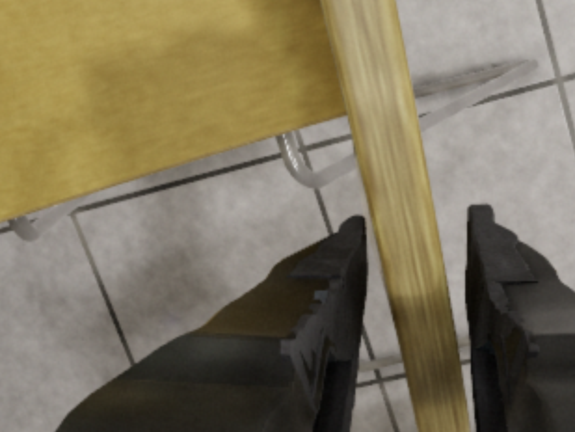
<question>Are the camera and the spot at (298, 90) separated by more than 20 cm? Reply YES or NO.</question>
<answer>YES</answer>
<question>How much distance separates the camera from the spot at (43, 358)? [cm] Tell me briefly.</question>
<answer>About 116.8 cm from the camera.</answer>
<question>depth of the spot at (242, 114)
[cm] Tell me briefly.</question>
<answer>Roughly 53.5 cm from the viewpoint.</answer>
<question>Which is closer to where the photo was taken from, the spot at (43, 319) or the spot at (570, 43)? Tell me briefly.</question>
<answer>The spot at (570, 43), by the look of it.</answer>
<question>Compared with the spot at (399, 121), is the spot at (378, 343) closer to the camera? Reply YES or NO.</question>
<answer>NO</answer>
